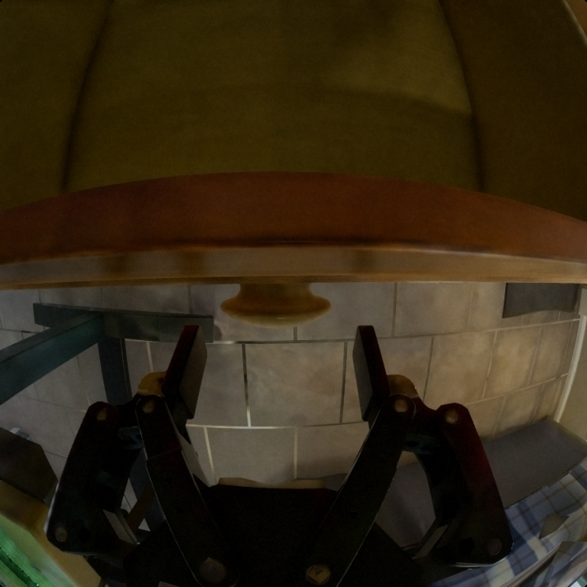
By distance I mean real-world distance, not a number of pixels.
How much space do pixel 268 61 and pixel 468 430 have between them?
24.0 cm

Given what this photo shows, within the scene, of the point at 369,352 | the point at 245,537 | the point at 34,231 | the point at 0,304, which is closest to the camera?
the point at 34,231

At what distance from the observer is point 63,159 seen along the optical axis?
0.489 ft

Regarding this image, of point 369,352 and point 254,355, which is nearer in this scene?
point 369,352

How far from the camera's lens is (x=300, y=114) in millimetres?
165

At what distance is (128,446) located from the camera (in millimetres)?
85

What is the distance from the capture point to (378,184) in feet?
0.118

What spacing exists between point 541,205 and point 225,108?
21.4 cm

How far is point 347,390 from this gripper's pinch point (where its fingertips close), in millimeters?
828

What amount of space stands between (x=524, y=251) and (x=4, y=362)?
1.897 feet

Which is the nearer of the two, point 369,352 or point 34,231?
point 34,231

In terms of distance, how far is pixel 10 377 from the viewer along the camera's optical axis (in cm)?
29.1

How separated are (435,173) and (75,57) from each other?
11.75 inches

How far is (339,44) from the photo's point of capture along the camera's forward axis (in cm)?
15.8

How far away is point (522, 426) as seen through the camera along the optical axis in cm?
102.0

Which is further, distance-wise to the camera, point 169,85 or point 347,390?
point 347,390

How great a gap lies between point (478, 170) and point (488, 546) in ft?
0.769

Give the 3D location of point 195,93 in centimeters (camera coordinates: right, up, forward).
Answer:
(-6.8, 13.9, 15.6)

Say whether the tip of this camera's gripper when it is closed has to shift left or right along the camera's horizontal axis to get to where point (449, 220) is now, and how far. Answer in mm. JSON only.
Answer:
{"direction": "right", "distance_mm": 30}

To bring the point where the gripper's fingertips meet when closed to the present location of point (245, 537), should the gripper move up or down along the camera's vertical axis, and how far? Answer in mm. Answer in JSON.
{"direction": "down", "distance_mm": 47}

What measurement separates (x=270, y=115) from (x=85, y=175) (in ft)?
0.459

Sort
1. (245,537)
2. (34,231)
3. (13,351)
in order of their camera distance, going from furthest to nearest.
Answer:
1. (13,351)
2. (245,537)
3. (34,231)

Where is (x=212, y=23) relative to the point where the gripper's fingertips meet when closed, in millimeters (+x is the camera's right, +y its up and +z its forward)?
(-57, 230, 14)

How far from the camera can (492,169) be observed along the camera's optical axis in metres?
0.164

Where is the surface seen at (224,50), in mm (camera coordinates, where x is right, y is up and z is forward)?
(-51, 179, 152)

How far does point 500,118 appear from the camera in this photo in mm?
142

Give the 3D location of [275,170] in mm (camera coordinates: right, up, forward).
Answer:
(-11, 78, 169)
